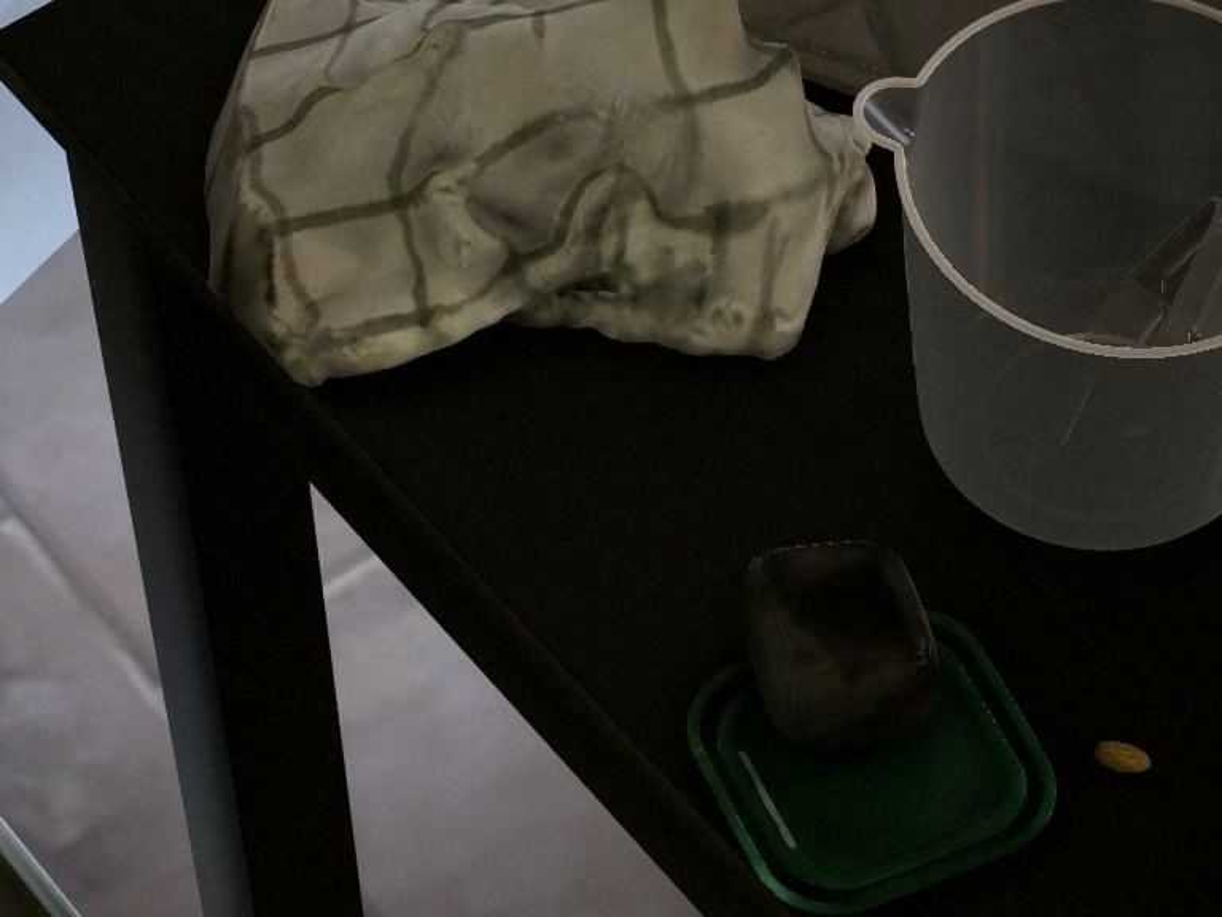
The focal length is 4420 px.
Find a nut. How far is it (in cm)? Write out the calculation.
Position in the image: (1109, 753)
Edges: (1094, 752), (1150, 763)
Size in the image = √((1150 - 1094)² + (763 - 752)²) = 57 px
True size ≈ 1.6 cm
Distance = focal length × true size / size in the image = 4420 × 1.6 / 57 = 124.1 cm
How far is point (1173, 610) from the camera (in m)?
1.293
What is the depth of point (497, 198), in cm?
134.4
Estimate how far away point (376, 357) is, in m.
1.341
